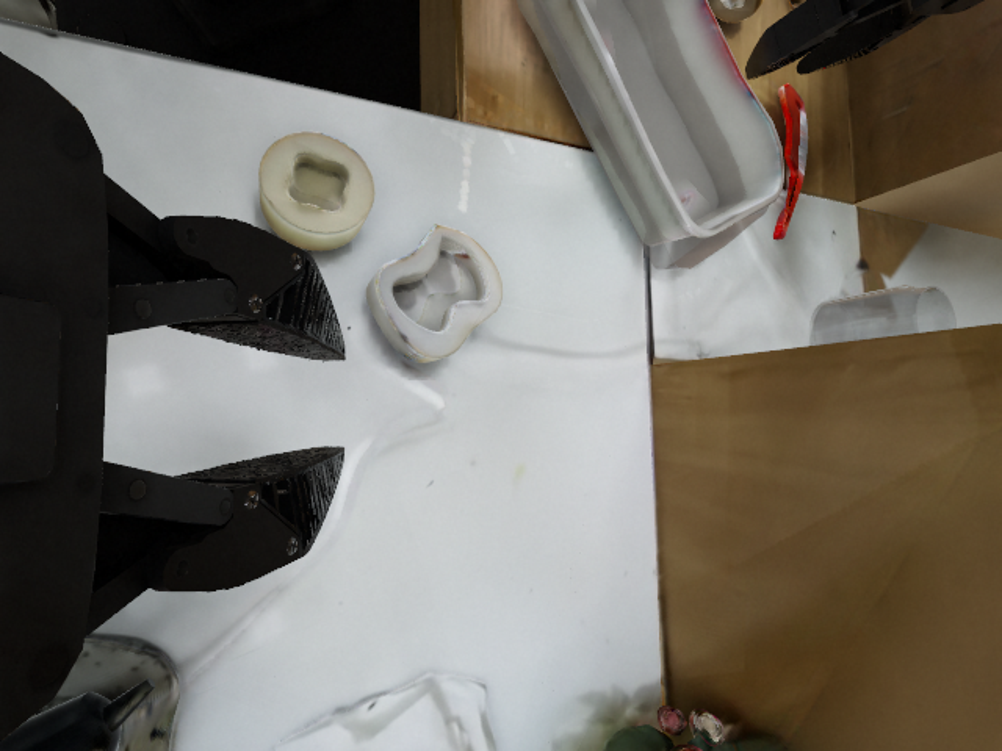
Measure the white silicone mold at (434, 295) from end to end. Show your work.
Actual size ≈ 8.8 cm
Edge pixels: (385, 335), (488, 253)
Size in pixels = √((488 − 385)² + (335 − 253)²) = 132 px
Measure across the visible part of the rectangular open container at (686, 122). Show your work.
Actual size ≈ 13.4 cm
Edge pixels: (588, 142), (737, 65)
Size in pixels = √((737 − 588)² + (142 − 65)²) = 168 px
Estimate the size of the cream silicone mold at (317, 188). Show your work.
Actual size ≈ 7.0 cm
Edge pixels: (317, 131), (317, 249)
Size in pixels = 249 − 131 = 118 px
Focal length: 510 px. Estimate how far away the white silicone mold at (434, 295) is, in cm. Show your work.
Distance from the camera = focal length × actual size / size in pixels = 510 × 8.8 / 132 = 34.0 cm
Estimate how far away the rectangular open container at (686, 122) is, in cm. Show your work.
Distance from the camera = focal length × actual size / size in pixels = 510 × 13.4 / 168 = 40.7 cm
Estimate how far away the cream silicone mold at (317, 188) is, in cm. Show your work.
Distance from the camera = focal length × actual size / size in pixels = 510 × 7.0 / 118 = 30.3 cm
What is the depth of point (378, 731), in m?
0.319
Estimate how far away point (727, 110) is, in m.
0.438
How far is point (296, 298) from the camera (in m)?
0.148
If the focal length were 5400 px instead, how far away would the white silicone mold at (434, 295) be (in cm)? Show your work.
Distance from the camera = focal length × actual size / size in pixels = 5400 × 8.8 / 132 = 360.0 cm
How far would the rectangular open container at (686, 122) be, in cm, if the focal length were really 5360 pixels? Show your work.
Distance from the camera = focal length × actual size / size in pixels = 5360 × 13.4 / 168 = 427.5 cm
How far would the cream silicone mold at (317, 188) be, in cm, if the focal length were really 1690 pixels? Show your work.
Distance from the camera = focal length × actual size / size in pixels = 1690 × 7.0 / 118 = 100.3 cm
